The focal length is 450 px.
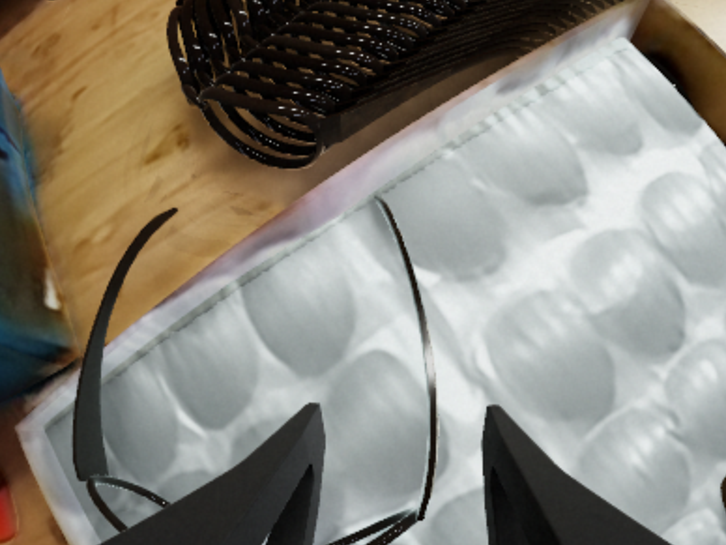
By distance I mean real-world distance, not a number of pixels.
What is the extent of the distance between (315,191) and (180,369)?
0.100 m

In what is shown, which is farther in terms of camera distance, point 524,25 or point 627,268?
point 524,25

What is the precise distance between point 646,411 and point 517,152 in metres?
0.132

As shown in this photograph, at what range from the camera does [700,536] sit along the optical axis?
14.5 cm

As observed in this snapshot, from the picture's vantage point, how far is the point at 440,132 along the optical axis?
7.63 inches

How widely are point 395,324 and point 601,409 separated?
9.6 cm

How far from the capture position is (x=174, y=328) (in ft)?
0.647

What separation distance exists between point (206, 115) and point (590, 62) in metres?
0.203

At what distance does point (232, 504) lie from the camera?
0.196 ft

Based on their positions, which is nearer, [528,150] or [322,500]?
[322,500]

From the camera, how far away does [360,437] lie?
178 millimetres

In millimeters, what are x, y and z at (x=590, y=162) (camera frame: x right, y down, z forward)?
(108, -52, 193)

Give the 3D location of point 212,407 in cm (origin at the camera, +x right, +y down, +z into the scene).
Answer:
(-6.7, 5.9, 18.7)

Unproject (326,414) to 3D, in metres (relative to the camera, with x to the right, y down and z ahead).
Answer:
(-0.016, 0.059, 0.181)

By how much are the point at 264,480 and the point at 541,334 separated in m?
0.143

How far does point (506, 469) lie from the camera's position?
0.077 m

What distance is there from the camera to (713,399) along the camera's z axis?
160mm

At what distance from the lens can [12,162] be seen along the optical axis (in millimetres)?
215

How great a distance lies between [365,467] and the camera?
175 mm

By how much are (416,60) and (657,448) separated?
20.5cm
